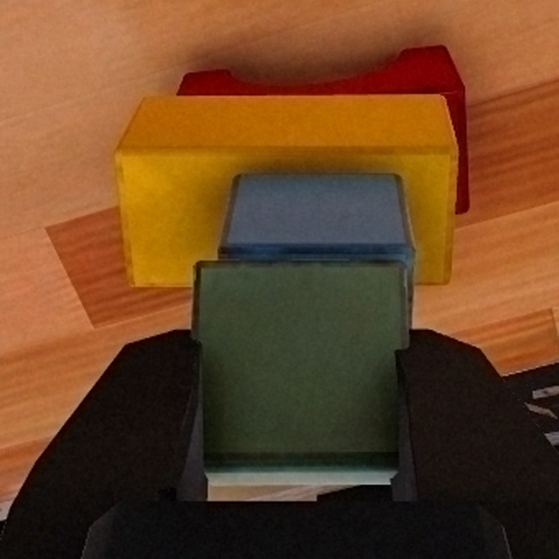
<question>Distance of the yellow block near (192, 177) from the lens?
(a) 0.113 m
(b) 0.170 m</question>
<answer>(b)</answer>
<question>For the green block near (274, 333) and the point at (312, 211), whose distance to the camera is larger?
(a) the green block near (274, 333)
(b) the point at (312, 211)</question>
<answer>(b)</answer>
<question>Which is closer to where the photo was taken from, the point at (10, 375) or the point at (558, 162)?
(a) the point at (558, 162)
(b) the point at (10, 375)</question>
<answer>(a)</answer>
